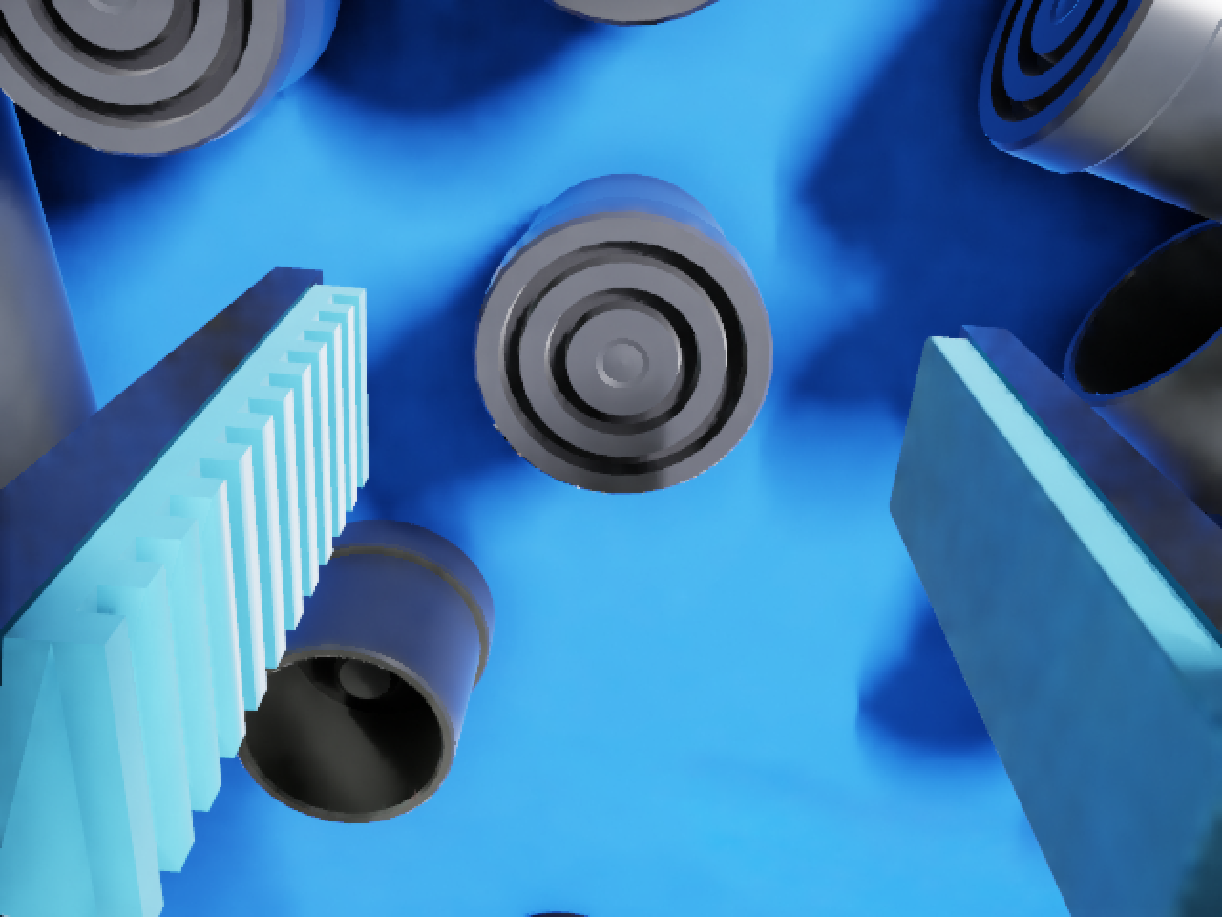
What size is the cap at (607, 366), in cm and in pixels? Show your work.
Physical size ~ 3.4 cm
Edge pixels: (529, 463), (721, 227)
Size in pixels = sqrt((721 - 529)**2 + (463 - 227)**2) = 304 px
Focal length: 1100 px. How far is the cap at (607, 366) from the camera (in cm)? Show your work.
Distance = focal length * physical size / size in pixels = 1100 * 3.4 / 304 = 12.3 cm
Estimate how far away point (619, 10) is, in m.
0.104
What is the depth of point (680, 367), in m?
0.121
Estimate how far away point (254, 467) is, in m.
0.061
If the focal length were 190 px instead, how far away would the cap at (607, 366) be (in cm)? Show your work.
Distance = focal length * physical size / size in pixels = 190 * 3.4 / 304 = 2.1 cm
